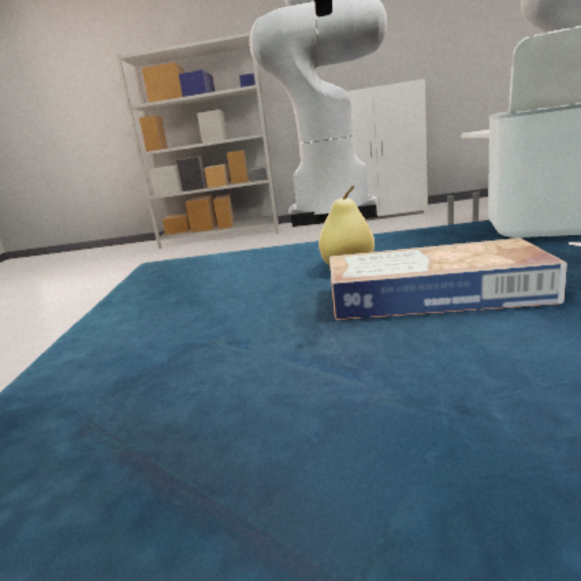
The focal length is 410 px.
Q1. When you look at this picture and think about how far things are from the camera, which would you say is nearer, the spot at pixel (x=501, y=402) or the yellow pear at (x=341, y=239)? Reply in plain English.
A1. The spot at pixel (x=501, y=402) is closer to the camera.

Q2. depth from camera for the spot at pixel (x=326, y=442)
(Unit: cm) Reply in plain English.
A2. It's 25 cm away.

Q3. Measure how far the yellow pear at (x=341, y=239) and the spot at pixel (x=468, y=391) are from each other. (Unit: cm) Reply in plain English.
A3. Best guess: 26 cm.

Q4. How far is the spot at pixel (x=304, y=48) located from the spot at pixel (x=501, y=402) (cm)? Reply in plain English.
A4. My estimate is 70 cm.

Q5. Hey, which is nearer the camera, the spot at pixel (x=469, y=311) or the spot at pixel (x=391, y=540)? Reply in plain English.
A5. That's the spot at pixel (x=391, y=540).

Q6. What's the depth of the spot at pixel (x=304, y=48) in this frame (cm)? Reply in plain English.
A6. Maybe 73 cm.

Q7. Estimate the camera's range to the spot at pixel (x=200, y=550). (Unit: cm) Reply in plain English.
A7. It's roughly 20 cm from the lens.

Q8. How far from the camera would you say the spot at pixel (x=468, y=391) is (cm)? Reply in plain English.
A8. Depth: 29 cm.

